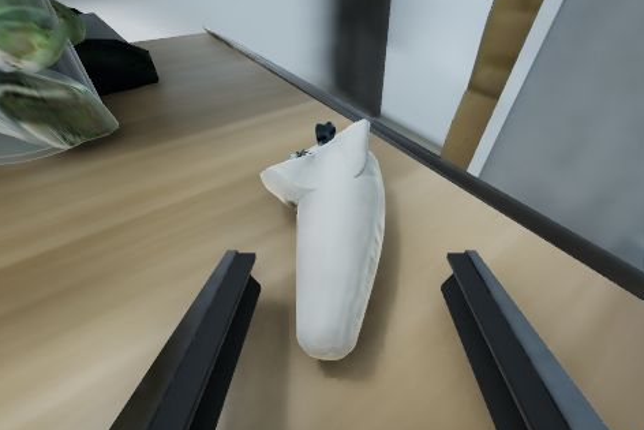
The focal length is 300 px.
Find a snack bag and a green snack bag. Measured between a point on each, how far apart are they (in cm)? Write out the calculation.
Snack bag: at (79, 118), depth ~ 23.2 cm
Green snack bag: at (33, 41), depth ~ 19.8 cm
Gap across the image ~ 4.2 cm
Depth gap = 23.2 - 19.8 = 3.4 cm
Distance = sqrt(gap across the image**2 + depth gap**2) = sqrt(4.2**2 + 3.4**2) = 5.4 cm
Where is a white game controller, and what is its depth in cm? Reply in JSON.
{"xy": [325, 191], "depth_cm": 13.9}
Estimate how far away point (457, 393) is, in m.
0.114
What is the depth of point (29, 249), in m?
0.166
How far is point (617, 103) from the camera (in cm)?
85.7
